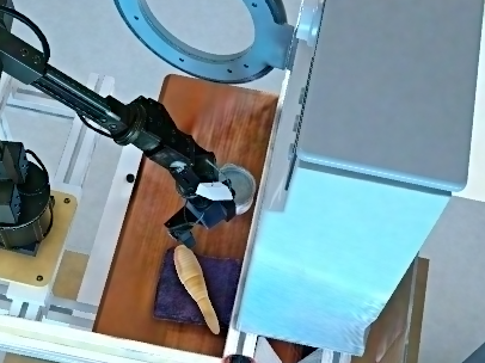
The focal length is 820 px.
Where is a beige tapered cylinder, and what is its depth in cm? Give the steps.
Location: (197, 289)
Edges: (180, 244), (207, 323)
Apparent size = √((207 − 180)² + (323 − 244)²) = 83 px
Physical size ≈ 11.3 cm
Depth = focal length × physical size ÷ apparent size = 820 × 11.3 ÷ 83 = 111.6 cm
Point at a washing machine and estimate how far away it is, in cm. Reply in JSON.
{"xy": [422, 7], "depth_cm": 74.0}
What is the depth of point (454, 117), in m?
0.69
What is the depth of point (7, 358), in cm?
171.7
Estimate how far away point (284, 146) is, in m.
0.79
